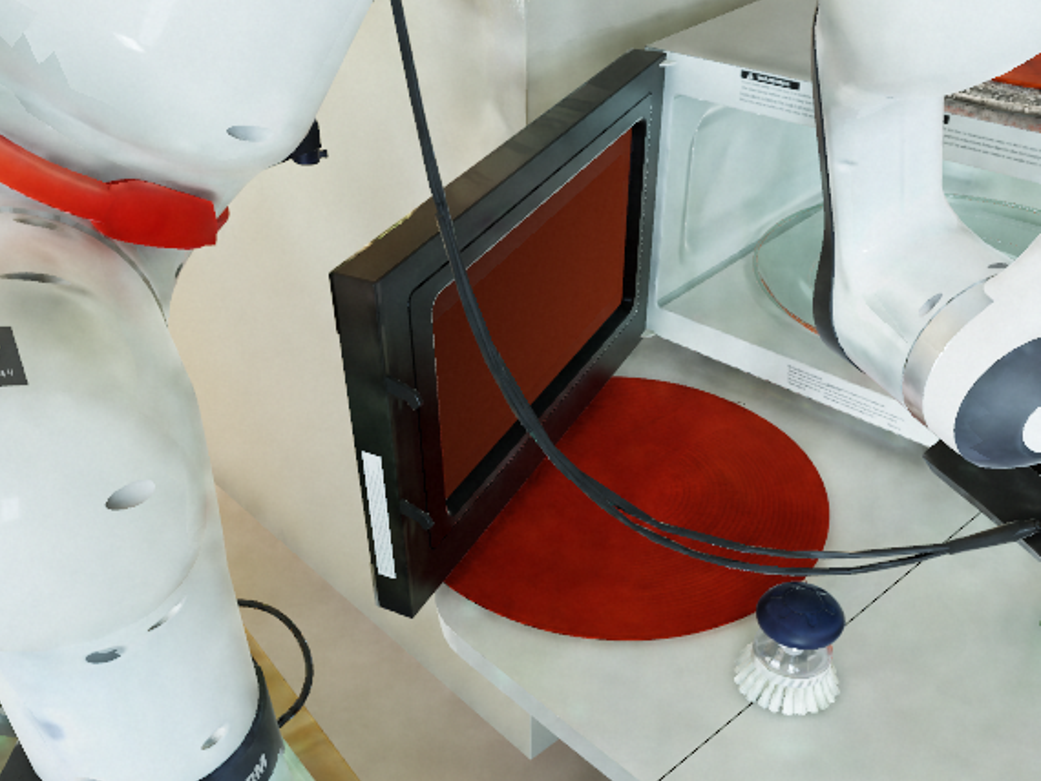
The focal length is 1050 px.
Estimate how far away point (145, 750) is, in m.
0.444
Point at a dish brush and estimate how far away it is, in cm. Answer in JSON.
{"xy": [773, 663], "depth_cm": 72.5}
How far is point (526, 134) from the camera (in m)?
0.780
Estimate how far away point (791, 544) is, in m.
0.867
